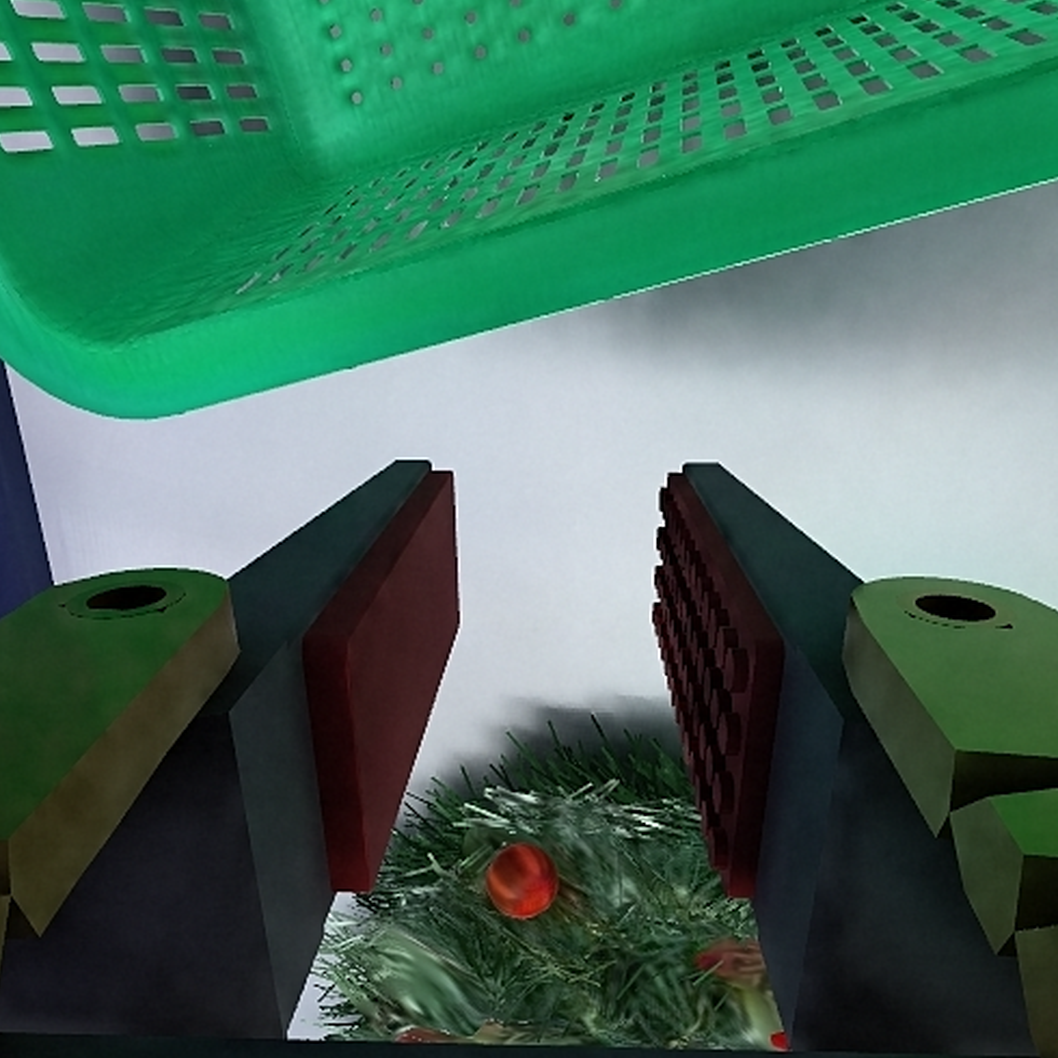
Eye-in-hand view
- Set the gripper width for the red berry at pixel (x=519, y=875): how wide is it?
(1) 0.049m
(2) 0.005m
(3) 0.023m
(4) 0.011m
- 3
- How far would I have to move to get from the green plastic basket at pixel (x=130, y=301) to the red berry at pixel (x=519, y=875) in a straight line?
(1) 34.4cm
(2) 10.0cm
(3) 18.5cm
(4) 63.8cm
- 3
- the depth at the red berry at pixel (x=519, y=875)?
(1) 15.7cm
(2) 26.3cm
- 2
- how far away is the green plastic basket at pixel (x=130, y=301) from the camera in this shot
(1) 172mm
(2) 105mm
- 1
